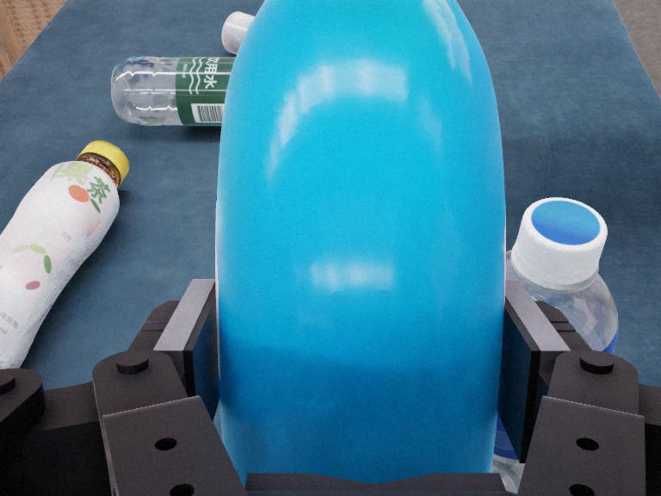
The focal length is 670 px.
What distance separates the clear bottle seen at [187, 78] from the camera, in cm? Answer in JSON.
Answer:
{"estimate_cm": 61.9}
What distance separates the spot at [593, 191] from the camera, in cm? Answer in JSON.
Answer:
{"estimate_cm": 58.1}
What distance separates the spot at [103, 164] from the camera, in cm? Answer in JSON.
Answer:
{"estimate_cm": 54.8}
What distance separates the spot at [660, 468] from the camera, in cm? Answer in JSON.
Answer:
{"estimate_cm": 10.0}
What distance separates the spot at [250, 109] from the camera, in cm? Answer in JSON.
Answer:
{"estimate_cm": 12.2}
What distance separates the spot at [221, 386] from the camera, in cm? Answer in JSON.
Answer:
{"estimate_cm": 13.3}
